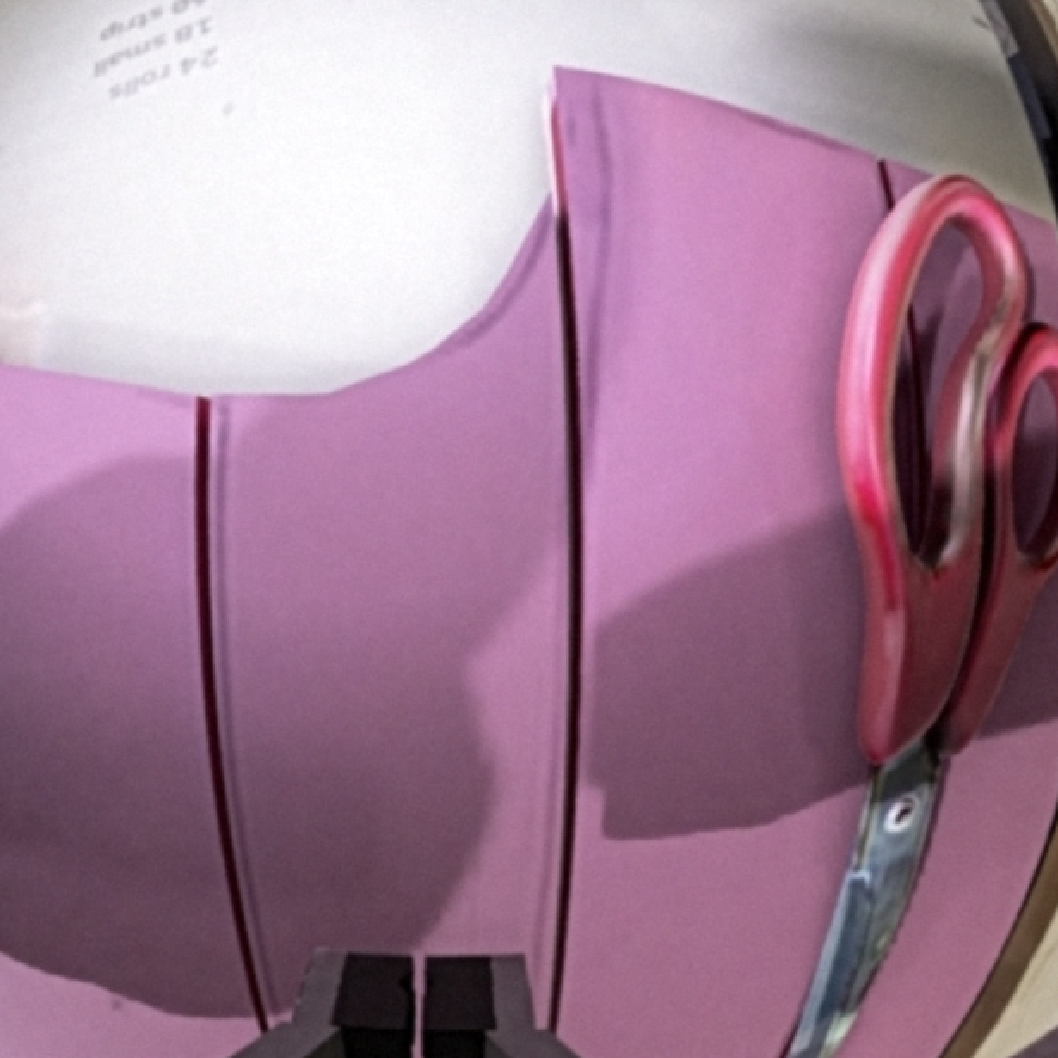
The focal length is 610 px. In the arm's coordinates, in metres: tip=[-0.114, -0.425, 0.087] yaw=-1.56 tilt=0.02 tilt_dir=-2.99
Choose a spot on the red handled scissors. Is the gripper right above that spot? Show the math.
Red handled scissors: pixel (947, 644)
Going straight down, the gripper lands at: (427, 864)
Offset right in the picture ≈ 0.099 m
Offset up in the picture ≈ 0.046 m
Picture right, in the arm's axes = (cos(yaw), sin(yaw)) = (cos(-1.56), sin(-1.56)) = (0.011, -1.000)
Picture up, in the arm's axes = (-sin(yaw), cos(yaw)) = (1.000, 0.011)
Move = offset right × picture right + offset up × picture up = 0.099 × (0.011, -1.000) + 0.046 × (1.000, 0.011) = (0.047, -0.098) m
Target = tip + move = (-0.114, -0.425) + (0.047, -0.098) = (-0.067, -0.523) m
Length of the move = √(0.047² + (-0.098)²) = 0.109 m
Lined up (within 0.02 m)? 0.109 ≥ 0.02, so no
